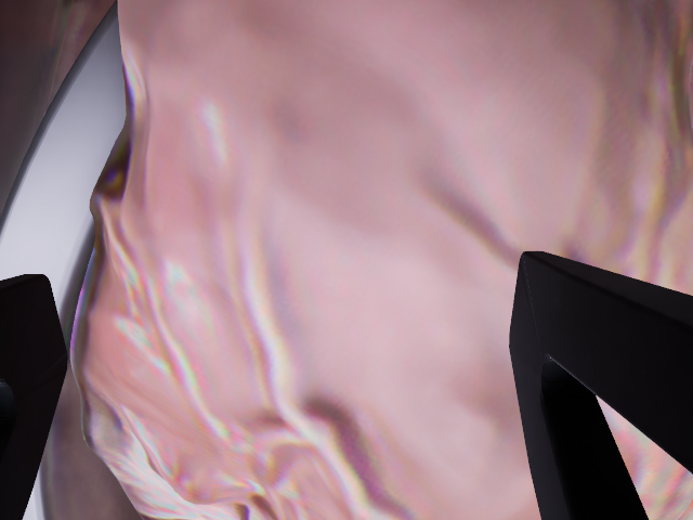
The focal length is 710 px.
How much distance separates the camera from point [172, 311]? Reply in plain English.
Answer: Maybe 12.9 centimeters.
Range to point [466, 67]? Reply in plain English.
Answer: 10.7 centimeters from the camera.
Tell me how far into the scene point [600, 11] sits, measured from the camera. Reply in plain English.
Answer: 10.5 centimeters from the camera.
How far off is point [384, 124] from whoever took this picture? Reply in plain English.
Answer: I'd say 11.1 centimeters.
